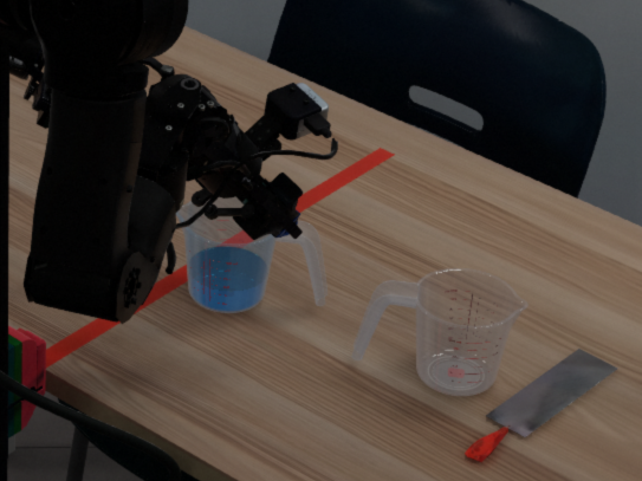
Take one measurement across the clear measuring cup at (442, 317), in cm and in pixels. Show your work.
Physical size ≈ 10.8 cm
Endpoints: (420, 377), (462, 268)
Size in the image = √((462 - 420)² + (377 - 268)²) = 117 px
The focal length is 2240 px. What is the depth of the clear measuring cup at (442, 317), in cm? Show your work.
Distance from the camera = focal length · physical size / size in the image = 2240 · 10.8 / 117 = 206.8 cm
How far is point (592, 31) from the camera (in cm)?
313.2
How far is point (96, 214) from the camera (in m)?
1.67
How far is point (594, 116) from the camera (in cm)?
243.3
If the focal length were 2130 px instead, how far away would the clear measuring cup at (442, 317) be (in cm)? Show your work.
Distance from the camera = focal length · physical size / size in the image = 2130 · 10.8 / 117 = 196.6 cm
